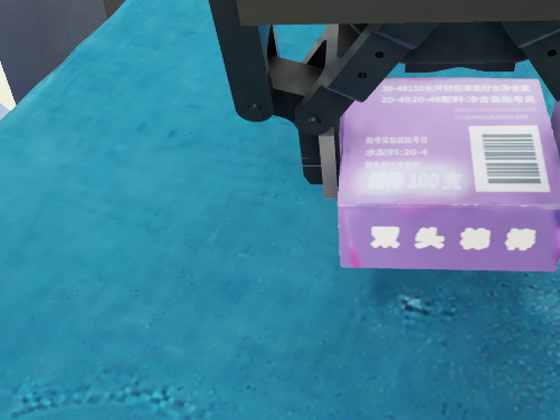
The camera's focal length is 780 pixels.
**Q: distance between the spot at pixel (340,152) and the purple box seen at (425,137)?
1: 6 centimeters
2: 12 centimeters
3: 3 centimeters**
3: 3 centimeters

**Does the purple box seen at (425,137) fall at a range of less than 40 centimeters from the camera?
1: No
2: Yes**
2: Yes

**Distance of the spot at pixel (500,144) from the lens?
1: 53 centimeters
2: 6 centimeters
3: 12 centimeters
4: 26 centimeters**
4: 26 centimeters

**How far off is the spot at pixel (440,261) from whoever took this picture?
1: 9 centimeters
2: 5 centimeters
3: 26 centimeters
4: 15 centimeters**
3: 26 centimeters

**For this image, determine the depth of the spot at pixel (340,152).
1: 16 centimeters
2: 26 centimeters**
2: 26 centimeters

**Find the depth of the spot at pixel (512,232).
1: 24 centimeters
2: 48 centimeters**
1: 24 centimeters

